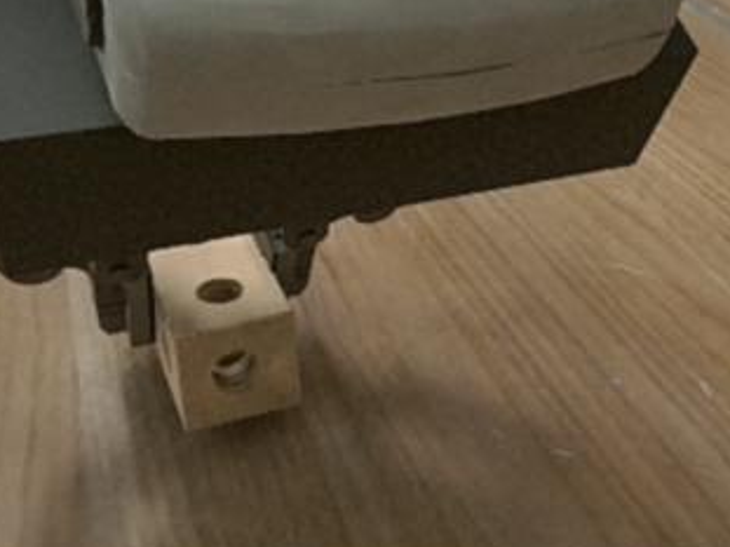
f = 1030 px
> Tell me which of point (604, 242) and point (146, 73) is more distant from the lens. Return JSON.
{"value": "point (604, 242)"}
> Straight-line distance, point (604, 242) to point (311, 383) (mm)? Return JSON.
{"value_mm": 125}
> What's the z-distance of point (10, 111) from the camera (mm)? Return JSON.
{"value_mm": 114}
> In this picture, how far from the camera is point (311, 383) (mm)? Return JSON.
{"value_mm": 295}
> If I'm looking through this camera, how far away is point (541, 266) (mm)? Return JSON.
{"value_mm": 346}
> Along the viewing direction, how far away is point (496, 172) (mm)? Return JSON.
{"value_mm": 146}
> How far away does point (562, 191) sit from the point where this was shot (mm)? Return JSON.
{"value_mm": 391}
